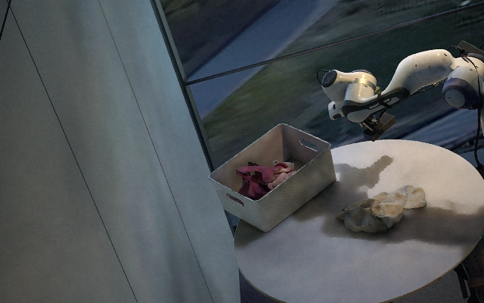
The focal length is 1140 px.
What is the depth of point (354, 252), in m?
3.867
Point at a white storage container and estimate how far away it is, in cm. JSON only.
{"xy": [275, 202], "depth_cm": 405.0}
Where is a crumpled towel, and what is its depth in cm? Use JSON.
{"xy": [371, 207], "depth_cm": 399.4}
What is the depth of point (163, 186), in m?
4.264
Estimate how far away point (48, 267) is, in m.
2.626
